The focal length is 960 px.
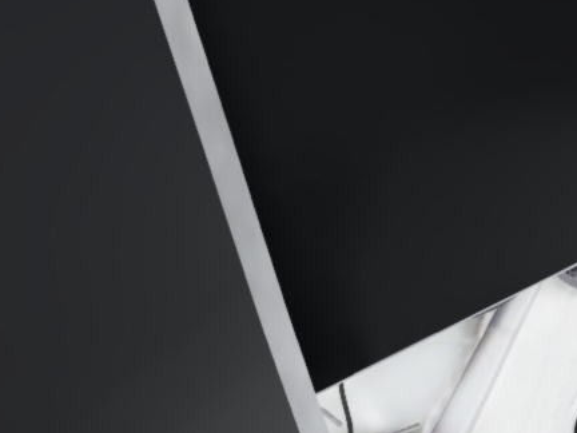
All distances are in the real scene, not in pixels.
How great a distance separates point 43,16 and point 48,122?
0.028 metres

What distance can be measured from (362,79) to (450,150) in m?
0.070

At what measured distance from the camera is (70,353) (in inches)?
9.93

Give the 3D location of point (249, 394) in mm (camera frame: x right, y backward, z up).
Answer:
(-13, -318, -59)

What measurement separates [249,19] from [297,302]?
13.7 cm

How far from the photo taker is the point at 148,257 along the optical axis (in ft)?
0.918

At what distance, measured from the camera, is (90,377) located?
25.8 cm

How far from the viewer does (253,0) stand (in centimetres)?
38.0

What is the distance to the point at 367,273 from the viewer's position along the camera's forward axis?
18.34 inches

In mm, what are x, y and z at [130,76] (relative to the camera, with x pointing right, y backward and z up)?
(-46, -275, 41)

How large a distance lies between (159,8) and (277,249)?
16.4cm

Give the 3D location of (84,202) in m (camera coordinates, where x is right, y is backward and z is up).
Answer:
(-0.056, -0.258, 0.004)

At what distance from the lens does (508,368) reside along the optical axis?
595 mm

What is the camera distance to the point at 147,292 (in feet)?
0.915

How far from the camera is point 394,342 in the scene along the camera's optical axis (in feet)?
1.615

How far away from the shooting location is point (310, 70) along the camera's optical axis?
40.7cm
